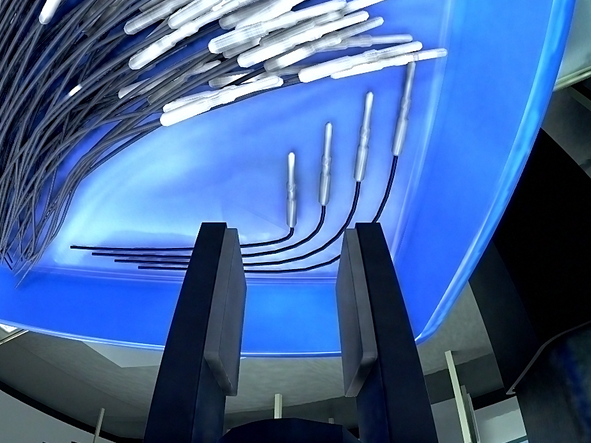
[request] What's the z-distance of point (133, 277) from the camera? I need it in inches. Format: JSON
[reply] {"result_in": 7.9}
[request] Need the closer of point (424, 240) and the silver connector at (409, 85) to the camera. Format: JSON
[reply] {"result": "silver connector at (409, 85)"}
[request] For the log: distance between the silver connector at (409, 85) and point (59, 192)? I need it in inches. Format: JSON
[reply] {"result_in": 6.5}
